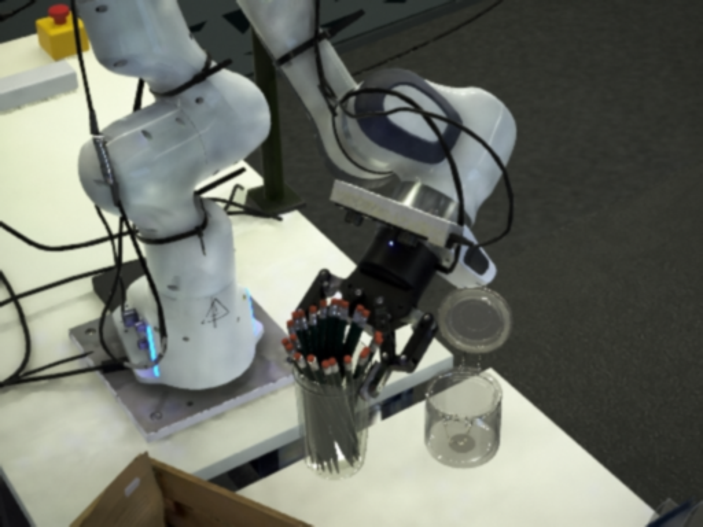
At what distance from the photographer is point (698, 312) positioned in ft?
10.20

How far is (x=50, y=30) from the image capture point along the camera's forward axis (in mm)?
2537

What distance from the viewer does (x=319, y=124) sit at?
1508 millimetres

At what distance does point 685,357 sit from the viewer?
2.99m

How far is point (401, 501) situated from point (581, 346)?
1.41m

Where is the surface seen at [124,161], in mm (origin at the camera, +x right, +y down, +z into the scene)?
(-255, -115, 1552)

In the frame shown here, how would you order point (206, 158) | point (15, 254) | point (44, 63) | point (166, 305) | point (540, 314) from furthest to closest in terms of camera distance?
point (540, 314)
point (44, 63)
point (15, 254)
point (166, 305)
point (206, 158)

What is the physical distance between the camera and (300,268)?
2045 millimetres

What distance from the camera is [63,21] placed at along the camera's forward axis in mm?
2553

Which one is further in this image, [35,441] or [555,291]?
[555,291]

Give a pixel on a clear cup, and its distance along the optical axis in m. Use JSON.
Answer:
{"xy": [327, 415], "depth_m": 1.361}

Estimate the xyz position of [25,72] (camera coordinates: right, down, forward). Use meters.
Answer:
(-0.577, -0.339, 2.450)

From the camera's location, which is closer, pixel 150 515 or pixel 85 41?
pixel 150 515

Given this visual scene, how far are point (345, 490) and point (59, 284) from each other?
54.8 cm

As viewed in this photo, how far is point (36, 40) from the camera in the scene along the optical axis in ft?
8.62

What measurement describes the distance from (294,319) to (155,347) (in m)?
0.47

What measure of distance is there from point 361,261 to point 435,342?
529mm

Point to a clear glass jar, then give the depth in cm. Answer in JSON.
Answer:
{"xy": [462, 431], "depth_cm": 169.1}

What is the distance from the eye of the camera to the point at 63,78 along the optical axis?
244.6 centimetres
